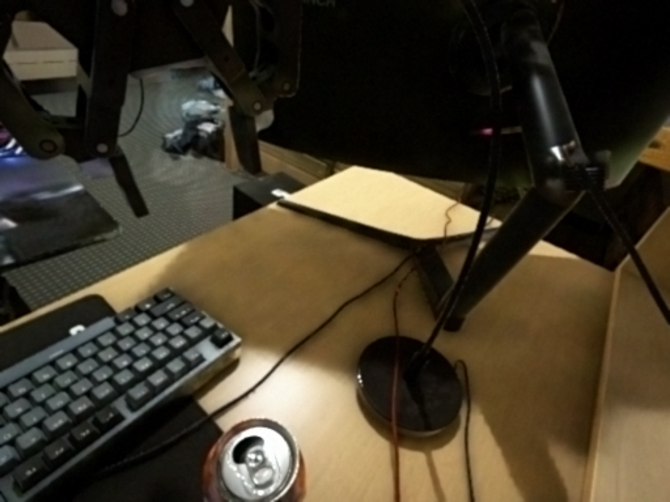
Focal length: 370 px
How distant is the black lamp located at column 418, row 394 from the point at column 75, row 22?
1. 48.1 in
2. 27.8 in
3. 83.2 in
4. 16.1 in
4
Estimate, in the real 3D scene, the distance from the point at column 360, row 97 to the point at column 364, row 326.
1. 20.2 in
2. 12.7 in
3. 8.0 in
4. 5.0 in
2
If I'm looking through this camera, how far away is the point at column 343, row 139?
1. 33.2 in
2. 23.1 in
2
If I'm looking through this camera, how far away is the point at column 360, row 97?
1. 21.0 in
2. 45.5 in
1
